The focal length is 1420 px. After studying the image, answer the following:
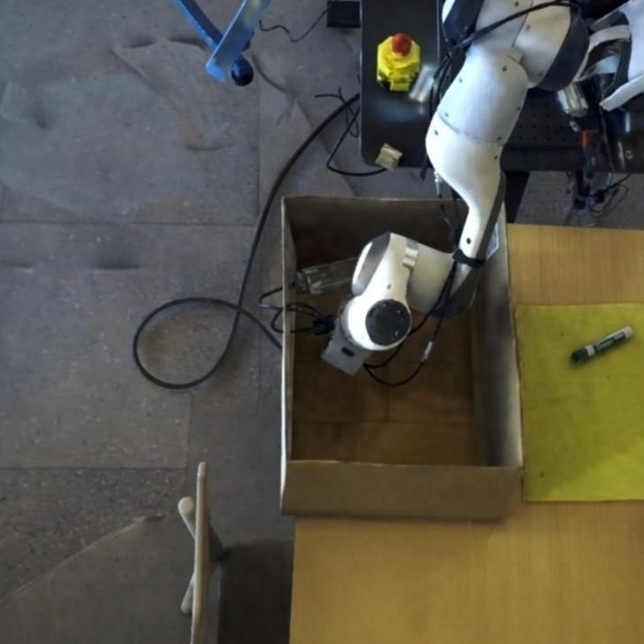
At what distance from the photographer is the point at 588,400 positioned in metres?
2.40

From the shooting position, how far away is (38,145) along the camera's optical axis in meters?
3.46

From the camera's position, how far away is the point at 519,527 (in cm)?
230.3

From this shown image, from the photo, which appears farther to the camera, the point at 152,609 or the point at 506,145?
the point at 152,609

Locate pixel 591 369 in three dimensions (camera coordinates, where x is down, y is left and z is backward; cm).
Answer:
(8.1, -46.1, -243.2)

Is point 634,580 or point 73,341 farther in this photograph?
point 73,341

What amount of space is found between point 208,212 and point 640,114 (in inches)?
46.04

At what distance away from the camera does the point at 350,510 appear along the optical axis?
89.17 inches

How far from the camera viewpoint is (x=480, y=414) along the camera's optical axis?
7.434 ft

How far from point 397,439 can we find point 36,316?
120.8 centimetres

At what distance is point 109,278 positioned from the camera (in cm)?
330.5

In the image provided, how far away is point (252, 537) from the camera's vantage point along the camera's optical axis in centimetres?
303.6

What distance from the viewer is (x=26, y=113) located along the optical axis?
3503mm

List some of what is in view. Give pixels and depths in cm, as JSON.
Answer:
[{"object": "white vr headset", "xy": [640, 79], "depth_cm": 241.3}, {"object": "green marker", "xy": [598, 345], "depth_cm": 243.2}, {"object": "emergency stop button", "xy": [404, 56], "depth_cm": 254.9}]

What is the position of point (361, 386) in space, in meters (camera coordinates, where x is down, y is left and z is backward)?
(0.109, -0.067, -2.400)

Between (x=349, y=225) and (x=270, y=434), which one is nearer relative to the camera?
(x=349, y=225)

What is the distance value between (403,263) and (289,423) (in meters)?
0.32

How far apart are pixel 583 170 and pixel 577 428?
1.578ft
